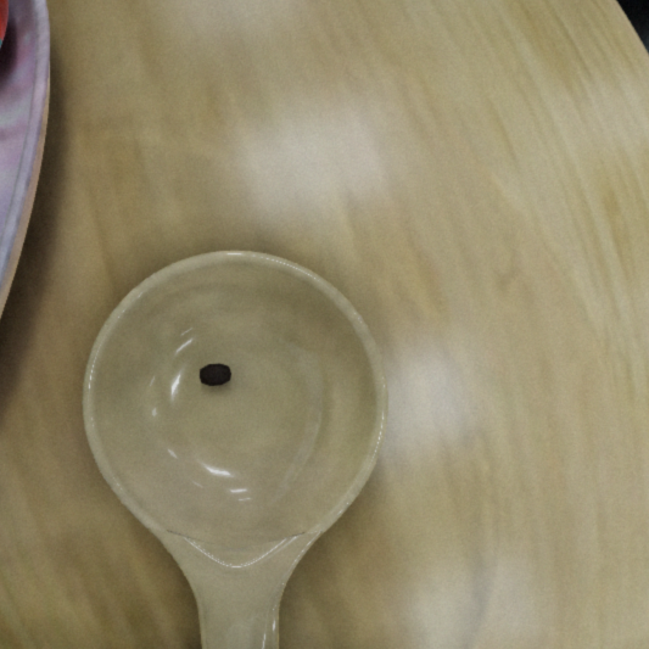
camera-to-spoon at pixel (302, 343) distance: 11 cm.
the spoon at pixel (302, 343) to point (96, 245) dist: 6 cm.
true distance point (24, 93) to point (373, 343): 13 cm.
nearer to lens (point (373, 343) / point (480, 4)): Point (373, 343).
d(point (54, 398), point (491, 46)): 17 cm.
